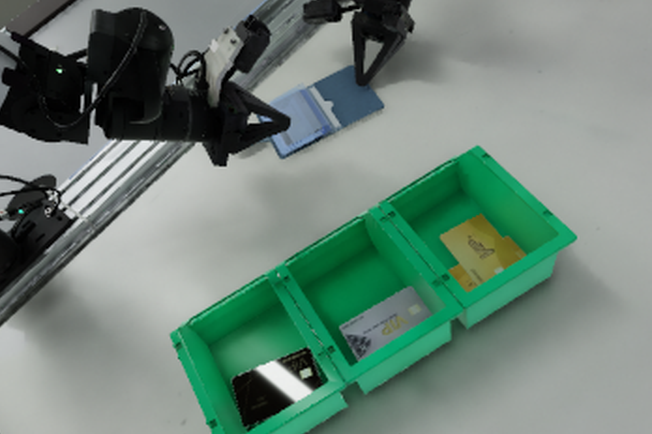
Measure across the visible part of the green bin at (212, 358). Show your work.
Actual span ≈ 12.1 cm
Opposite edges: (200, 404), (315, 334)
Span in pixels = √((315 − 200)² + (404 − 334)²) = 135 px
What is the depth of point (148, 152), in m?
0.75
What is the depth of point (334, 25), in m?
0.80
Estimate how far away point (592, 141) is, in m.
0.60
